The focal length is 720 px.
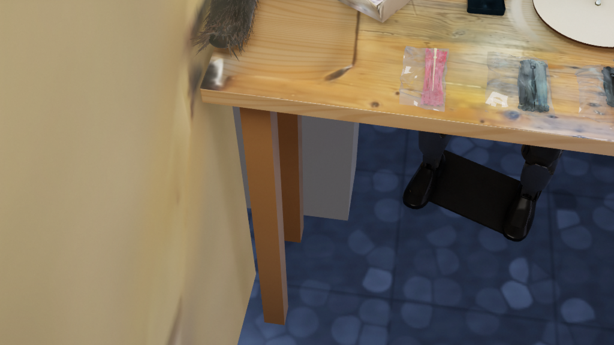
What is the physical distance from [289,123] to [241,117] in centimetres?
36.3

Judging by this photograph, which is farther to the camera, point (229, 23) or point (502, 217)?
point (502, 217)

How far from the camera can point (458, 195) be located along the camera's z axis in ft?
6.49

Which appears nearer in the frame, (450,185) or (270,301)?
(270,301)

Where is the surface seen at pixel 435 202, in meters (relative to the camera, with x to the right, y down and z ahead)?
(0.351, 0.081, 1.965)

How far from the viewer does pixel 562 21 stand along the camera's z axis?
1162mm

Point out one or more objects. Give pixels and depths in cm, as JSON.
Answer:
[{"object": "black feather duster", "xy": [232, 21], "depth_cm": 107.1}]

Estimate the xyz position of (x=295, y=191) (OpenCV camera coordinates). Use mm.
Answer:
(-27, 47, 1721)

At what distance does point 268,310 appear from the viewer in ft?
5.57

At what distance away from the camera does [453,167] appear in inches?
80.34

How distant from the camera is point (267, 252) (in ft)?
4.91

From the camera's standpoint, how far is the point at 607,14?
1.17 m

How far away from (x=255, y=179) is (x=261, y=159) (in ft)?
0.21

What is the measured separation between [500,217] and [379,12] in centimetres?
94.1

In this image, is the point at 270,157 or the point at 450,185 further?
the point at 450,185

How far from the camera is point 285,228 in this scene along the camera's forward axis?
6.073 feet

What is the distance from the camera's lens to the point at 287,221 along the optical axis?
1.82 m

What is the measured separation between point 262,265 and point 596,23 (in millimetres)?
808
